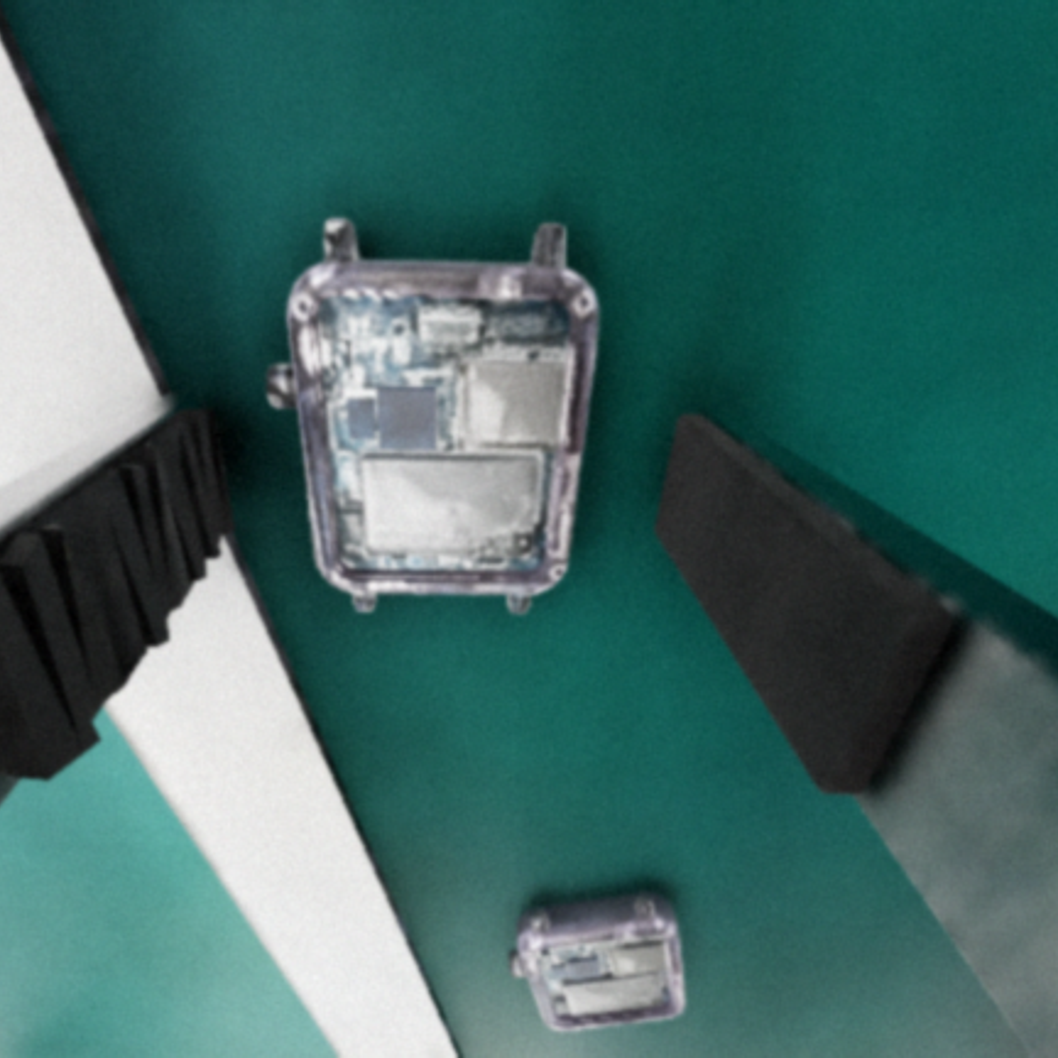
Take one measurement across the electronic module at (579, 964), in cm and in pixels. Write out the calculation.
Physical size ≈ 4.2 cm
Edges: (512, 973), (680, 952)
Apparent size = √((680 − 512)² + (973 − 952)²) = 169 px
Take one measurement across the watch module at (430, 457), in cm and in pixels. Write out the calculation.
Physical size ≈ 4.7 cm
Edges: (427, 592), (435, 260)
Apparent size = √((435 − 427)² + (592 − 260)²) = 332 px
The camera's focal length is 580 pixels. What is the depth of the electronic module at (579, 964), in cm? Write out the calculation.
Distance = focal length × physical size / apparent size = 580 × 4.2 / 169 = 14.4 cm
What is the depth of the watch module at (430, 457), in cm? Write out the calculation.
Distance = focal length × physical size / apparent size = 580 × 4.7 / 332 = 8.2 cm
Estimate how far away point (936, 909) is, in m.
0.04
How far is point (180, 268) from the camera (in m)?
0.08
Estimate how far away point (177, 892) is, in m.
0.14
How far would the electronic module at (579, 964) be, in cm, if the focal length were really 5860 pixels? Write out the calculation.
Distance = focal length × physical size / apparent size = 5860 × 4.2 / 169 = 145.6 cm
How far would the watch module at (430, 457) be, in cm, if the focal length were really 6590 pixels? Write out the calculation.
Distance = focal length × physical size / apparent size = 6590 × 4.7 / 332 = 93.3 cm
